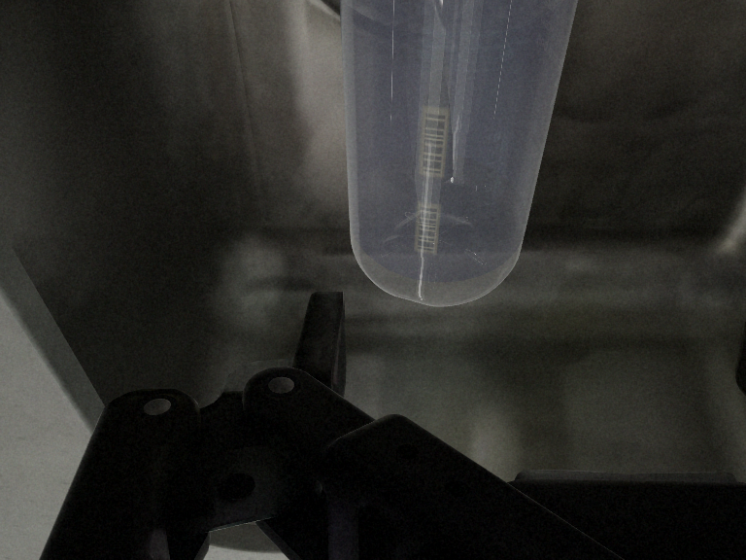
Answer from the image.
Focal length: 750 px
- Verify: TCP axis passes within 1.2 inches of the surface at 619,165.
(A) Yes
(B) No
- (B)
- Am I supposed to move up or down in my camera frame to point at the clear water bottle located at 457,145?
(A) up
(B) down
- (A)
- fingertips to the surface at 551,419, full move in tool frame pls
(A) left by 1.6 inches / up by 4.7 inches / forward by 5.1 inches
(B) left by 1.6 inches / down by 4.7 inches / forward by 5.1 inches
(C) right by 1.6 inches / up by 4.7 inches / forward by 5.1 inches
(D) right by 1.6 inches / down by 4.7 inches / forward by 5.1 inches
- (D)
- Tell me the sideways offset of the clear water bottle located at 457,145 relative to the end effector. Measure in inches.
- Left by 0.5 inches.
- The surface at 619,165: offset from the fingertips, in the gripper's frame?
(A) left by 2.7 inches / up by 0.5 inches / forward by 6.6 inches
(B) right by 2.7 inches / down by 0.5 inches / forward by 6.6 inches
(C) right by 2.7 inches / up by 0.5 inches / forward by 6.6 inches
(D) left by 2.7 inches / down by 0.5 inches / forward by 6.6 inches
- (B)
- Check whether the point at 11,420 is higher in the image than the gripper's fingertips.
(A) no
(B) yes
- (A)
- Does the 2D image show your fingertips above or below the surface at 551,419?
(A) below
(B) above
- (B)
